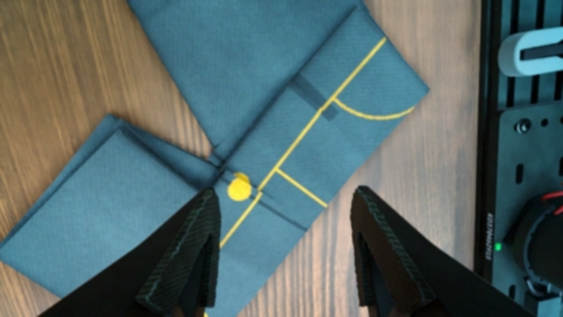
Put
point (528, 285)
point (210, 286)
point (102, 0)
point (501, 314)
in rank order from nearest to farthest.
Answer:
point (501, 314), point (210, 286), point (102, 0), point (528, 285)

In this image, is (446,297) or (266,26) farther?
(266,26)

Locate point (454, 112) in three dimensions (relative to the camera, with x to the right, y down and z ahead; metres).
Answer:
(0.136, -0.036, 0.243)

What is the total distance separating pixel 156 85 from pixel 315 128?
111 mm

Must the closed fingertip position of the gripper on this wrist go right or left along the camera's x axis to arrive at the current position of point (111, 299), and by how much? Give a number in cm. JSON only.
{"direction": "left", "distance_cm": 2.9}

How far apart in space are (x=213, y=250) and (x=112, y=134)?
0.485ft

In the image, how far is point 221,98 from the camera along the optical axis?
20.9 centimetres

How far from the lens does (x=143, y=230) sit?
0.679 feet

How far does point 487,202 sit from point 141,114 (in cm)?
26.5

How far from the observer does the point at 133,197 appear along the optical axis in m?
0.20

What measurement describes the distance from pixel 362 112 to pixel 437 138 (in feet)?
0.24

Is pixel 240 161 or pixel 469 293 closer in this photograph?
pixel 469 293

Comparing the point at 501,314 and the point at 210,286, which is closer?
the point at 501,314

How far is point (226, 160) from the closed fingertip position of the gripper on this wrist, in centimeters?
12.6

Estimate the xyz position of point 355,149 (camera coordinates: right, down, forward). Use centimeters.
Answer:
(5.4, -0.7, 22.7)

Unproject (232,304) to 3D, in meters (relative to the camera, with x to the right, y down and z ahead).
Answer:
(-0.038, 0.113, 0.239)

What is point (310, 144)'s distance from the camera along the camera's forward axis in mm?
219

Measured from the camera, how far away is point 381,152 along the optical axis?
0.791 ft

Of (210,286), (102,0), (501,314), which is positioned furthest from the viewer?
(102,0)

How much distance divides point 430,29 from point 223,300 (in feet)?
0.83

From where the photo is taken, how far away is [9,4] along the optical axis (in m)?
0.18

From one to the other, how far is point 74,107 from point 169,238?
0.18 meters

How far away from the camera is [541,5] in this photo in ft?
0.72

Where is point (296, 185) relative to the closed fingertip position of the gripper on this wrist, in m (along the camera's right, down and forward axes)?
(0.009, 0.006, 0.124)

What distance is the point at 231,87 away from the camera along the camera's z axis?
0.684 ft

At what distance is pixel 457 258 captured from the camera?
27.4 centimetres

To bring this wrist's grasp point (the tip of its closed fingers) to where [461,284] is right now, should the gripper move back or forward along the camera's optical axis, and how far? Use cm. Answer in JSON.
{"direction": "back", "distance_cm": 4.8}
